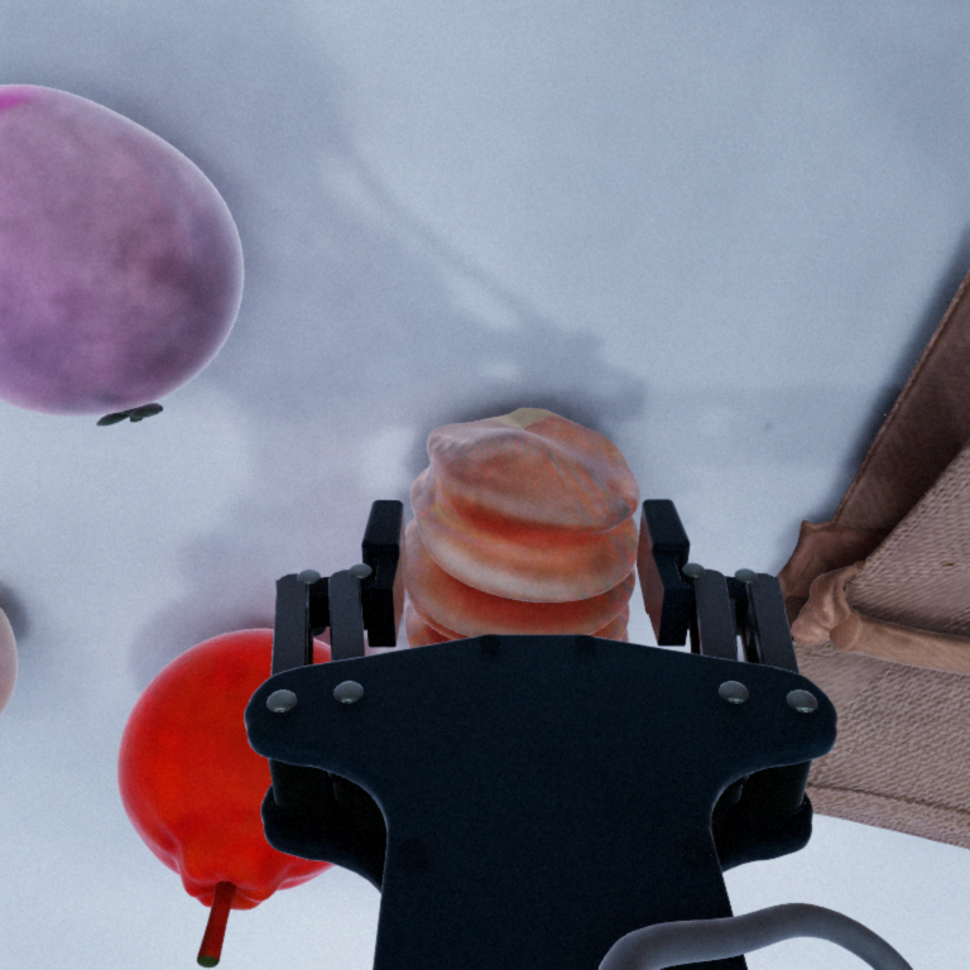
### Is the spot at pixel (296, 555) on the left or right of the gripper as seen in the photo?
left

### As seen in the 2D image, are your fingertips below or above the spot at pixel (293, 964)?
above

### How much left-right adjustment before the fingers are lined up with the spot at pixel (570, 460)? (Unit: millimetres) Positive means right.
+13

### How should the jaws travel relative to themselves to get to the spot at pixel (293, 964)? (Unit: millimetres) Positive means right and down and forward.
(-103, +312, +99)

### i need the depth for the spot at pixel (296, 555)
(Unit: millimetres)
278

